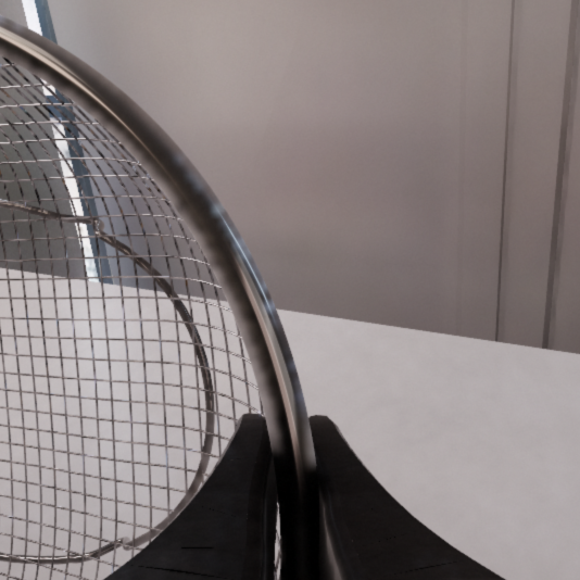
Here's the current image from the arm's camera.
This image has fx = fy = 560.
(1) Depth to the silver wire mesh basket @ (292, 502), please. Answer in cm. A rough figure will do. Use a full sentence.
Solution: The depth at the silver wire mesh basket @ (292, 502) is 9 cm.
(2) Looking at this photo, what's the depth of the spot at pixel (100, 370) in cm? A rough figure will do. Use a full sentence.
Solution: The distance from the camera to the spot at pixel (100, 370) is 44 cm.
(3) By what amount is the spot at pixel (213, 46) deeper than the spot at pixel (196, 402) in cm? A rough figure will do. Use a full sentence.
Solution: The spot at pixel (213, 46) is more remote from the camera than the spot at pixel (196, 402) by 52 cm.
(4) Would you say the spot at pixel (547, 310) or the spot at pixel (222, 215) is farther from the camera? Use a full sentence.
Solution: Comparing how far the spot at pixel (547, 310) and the spot at pixel (222, 215) are from the camera, the farther is the spot at pixel (547, 310).
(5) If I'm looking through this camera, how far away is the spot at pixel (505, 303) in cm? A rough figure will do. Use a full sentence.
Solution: In this image, the depth of the spot at pixel (505, 303) is roughly 87 cm.
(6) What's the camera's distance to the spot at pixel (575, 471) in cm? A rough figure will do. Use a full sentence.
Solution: In camera coordinates, the spot at pixel (575, 471) has a depth of 31 cm.
